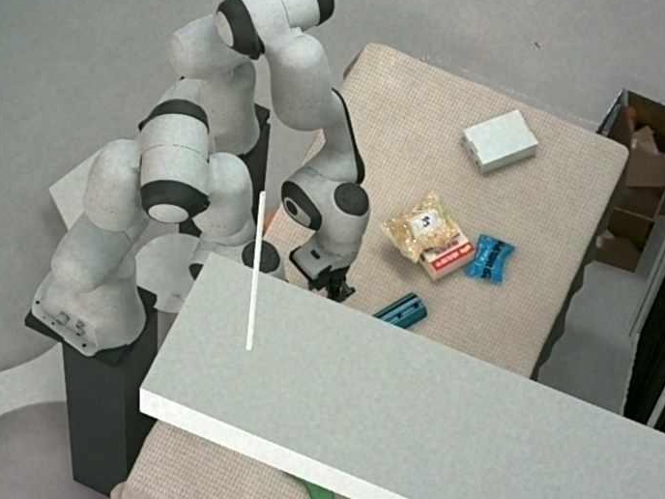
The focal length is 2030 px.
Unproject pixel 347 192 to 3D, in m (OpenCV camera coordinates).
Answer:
(0.028, -0.105, 3.776)

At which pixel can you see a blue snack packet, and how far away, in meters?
(493,253), 4.145 meters

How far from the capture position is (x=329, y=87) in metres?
3.653

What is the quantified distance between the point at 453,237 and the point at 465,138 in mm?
250

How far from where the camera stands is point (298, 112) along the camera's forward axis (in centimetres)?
364.6

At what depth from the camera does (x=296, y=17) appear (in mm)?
3605

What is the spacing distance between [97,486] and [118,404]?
0.496 m

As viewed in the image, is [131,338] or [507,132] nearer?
[131,338]

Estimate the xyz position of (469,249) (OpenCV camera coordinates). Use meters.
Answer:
(0.277, 0.001, 4.120)

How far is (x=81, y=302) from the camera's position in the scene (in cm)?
388.5

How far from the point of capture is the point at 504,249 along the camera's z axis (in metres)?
4.156

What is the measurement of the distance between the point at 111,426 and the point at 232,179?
98.3 centimetres

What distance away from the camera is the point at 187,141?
11.194 feet

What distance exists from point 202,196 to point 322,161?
0.484 meters

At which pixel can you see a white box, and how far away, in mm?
[506, 145], 4252 mm

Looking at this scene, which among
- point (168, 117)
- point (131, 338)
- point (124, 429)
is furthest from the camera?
point (124, 429)

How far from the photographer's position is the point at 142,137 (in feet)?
11.341

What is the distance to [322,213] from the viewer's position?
12.474 ft

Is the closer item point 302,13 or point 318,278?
point 302,13
